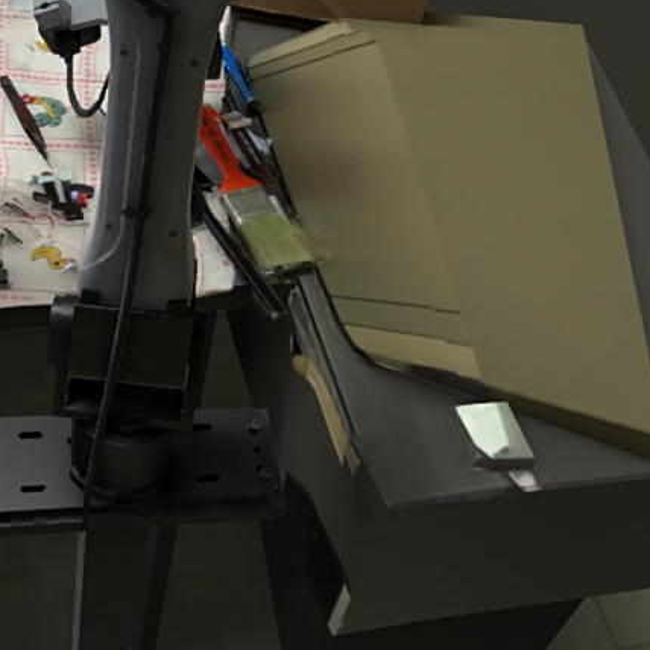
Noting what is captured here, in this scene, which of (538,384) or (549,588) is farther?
(549,588)

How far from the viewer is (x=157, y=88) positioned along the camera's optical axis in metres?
0.565

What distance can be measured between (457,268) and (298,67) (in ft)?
0.860

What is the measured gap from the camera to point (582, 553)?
92.1 cm

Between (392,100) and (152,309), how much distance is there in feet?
1.492

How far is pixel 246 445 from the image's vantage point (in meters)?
0.775

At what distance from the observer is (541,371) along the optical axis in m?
0.856

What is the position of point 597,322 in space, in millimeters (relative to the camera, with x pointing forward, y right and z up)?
(890, 207, 2)

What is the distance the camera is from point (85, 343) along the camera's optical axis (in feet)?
2.140

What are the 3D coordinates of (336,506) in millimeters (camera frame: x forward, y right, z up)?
(867, 8, -135)

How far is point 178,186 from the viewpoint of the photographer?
60.5 centimetres

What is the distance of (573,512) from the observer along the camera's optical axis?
85.9 cm

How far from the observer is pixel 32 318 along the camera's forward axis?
33.33 inches

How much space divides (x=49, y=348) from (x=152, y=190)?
0.412ft

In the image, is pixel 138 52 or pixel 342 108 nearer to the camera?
pixel 138 52

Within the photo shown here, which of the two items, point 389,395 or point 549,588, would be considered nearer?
point 389,395

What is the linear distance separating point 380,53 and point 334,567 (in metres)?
0.468
